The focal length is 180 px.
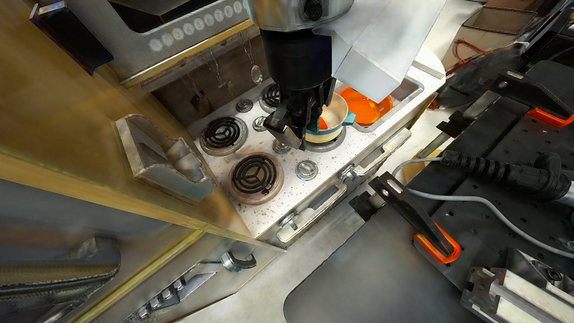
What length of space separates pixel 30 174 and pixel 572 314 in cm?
34.1

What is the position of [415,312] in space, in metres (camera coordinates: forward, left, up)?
(0.183, -0.130, -0.153)

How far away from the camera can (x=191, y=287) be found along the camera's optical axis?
14.15 inches

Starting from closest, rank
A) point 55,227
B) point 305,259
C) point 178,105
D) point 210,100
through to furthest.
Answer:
point 55,227 → point 178,105 → point 210,100 → point 305,259

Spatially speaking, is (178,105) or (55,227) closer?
(55,227)

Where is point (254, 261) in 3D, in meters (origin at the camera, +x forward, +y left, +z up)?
(0.439, 0.080, -0.242)

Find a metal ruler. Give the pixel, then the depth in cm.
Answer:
(433,72), 52.6 cm

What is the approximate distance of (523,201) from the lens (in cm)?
20.9

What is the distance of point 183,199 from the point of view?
0.17 metres

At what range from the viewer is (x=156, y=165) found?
128 mm

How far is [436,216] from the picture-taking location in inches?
8.30

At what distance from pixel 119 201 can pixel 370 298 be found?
0.24 meters

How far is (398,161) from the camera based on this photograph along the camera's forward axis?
1.01 metres

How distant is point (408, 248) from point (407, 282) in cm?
3.5

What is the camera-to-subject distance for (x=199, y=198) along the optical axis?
0.614ft

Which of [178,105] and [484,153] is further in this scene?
[178,105]

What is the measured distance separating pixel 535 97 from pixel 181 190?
0.46 m

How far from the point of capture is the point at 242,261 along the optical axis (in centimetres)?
36.4
